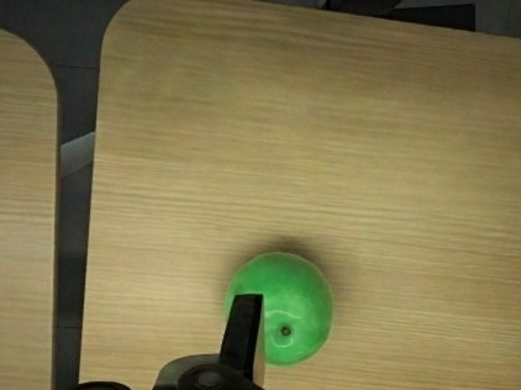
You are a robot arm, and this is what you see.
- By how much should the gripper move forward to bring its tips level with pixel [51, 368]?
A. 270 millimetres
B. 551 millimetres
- A.
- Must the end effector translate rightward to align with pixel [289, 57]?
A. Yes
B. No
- B.
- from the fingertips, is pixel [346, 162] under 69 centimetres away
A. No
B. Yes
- B.
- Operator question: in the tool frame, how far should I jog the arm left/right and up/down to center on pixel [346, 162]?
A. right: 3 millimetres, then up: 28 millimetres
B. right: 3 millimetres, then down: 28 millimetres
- B.
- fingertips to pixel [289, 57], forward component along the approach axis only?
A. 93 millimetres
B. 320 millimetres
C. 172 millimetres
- B.
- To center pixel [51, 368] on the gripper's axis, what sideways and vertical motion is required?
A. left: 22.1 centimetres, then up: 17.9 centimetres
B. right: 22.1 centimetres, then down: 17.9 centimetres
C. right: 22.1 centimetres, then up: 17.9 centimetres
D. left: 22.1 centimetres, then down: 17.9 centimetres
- D.
